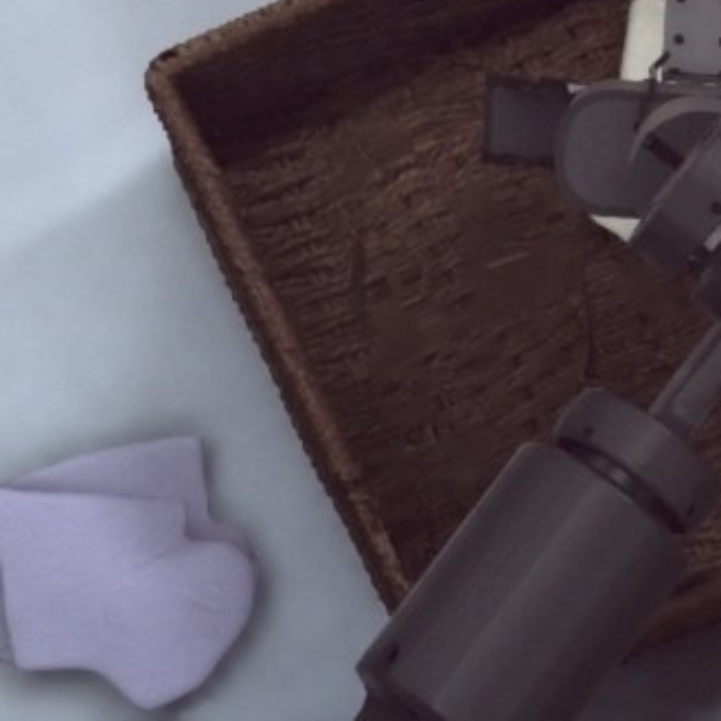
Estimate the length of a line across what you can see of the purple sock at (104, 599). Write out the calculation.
Physical size ~ 7.0 cm
Endpoints: (100, 674), (111, 493)
Apparent size = sqrt((111 - 100)**2 + (674 - 493)**2) = 181 px
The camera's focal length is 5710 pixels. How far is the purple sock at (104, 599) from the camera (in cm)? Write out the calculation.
Distance = focal length * physical size / apparent size = 5710 * 7.0 / 181 = 220.8 cm
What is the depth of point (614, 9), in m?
2.212
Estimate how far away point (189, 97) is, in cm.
214.6
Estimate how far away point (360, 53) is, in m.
2.186
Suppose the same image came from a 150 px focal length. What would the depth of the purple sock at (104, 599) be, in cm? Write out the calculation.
Distance = focal length * physical size / apparent size = 150 * 7.0 / 181 = 5.8 cm
